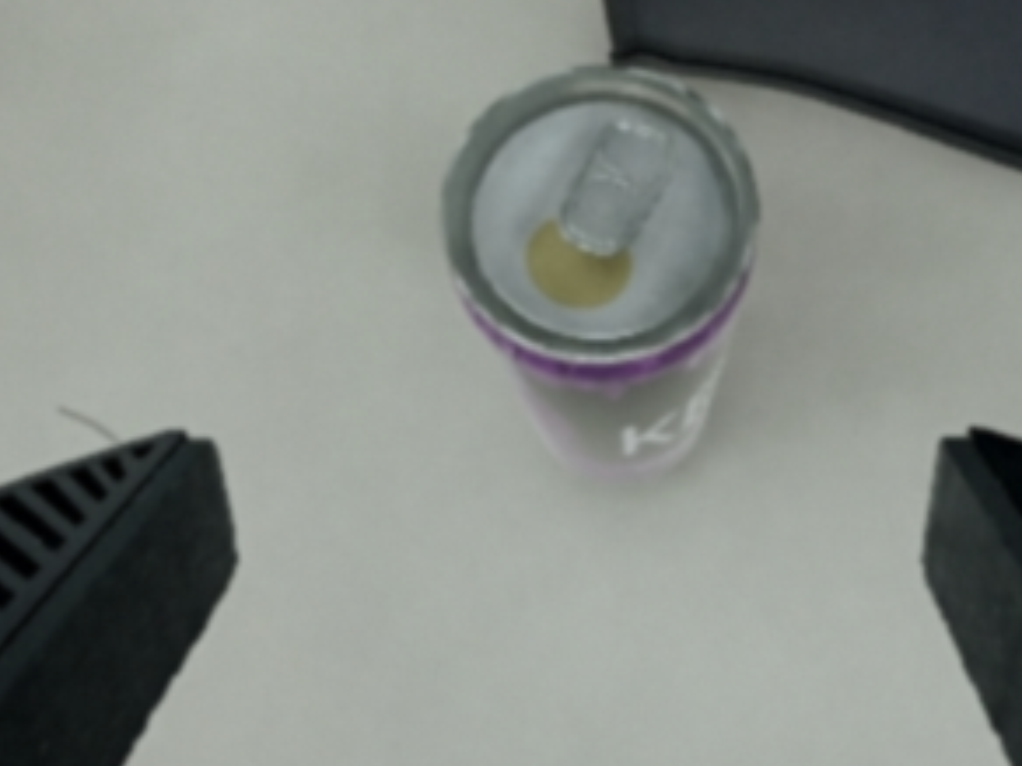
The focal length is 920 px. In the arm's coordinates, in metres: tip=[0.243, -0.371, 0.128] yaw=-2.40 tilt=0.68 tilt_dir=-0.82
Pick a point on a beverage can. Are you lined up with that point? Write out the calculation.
Beverage can: at (551, 215)
Spot straight below the gripper: (615, 558)
Gap right in the picture ≈ -0.008 m
Gap up in the picture ≈ 0.052 m
Picture right, in the arm's axes = (cos(yaw), sin(yaw)) = (cos(-2.40), sin(-2.40)) = (-0.737, -0.675)
Picture up, in the arm's axes = (-sin(yaw), cos(yaw)) = (0.675, -0.737)
Move = gap right × picture right + gap up × picture up = -0.008 × (-0.737, -0.675) + 0.052 × (0.675, -0.737) = (0.041, -0.033) m
New position = tip + move = (0.243, -0.371) + (0.041, -0.033) = (0.284, -0.404) m
Length of the move = √(0.041² + (-0.033)²) = 0.053 m
Lined up (within 0.02 m)? 0.053 ≥ 0.02, so no
